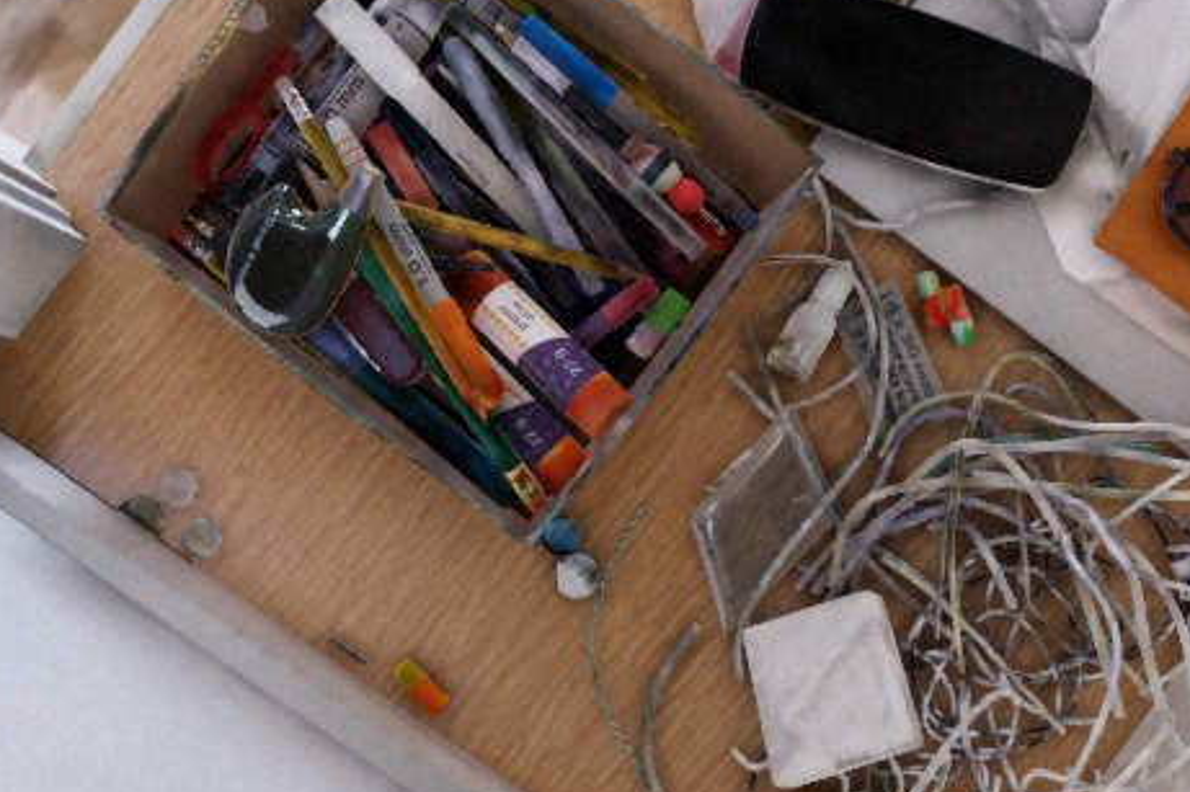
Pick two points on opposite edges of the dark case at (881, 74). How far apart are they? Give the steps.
Real size ≈ 16.4 cm
Opposite edges: (746, 29), (1078, 140)
Size in pixels = √((1078 − 746)² + (140 − 29)²) = 350 px
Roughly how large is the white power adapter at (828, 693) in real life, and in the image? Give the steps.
Real size ≈ 7.6 cm
Opposite edges: (804, 609), (851, 768)
Size in pixels = √((851 − 804)² + (768 − 609)²) = 166 px
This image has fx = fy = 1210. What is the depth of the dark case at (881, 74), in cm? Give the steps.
Distance from the camera = focal length × real size / size in pixels = 1210 × 16.4 / 350 = 56.7 cm
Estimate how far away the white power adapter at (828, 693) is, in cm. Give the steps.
Distance from the camera = focal length × real size / size in pixels = 1210 × 7.6 / 166 = 55.4 cm
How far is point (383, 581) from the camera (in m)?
0.596
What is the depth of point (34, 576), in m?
0.478
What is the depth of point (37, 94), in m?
1.287
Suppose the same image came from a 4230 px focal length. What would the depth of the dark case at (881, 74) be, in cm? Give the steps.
Distance from the camera = focal length × real size / size in pixels = 4230 × 16.4 / 350 = 198.2 cm
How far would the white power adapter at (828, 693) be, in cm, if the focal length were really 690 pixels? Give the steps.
Distance from the camera = focal length × real size / size in pixels = 690 × 7.6 / 166 = 31.6 cm
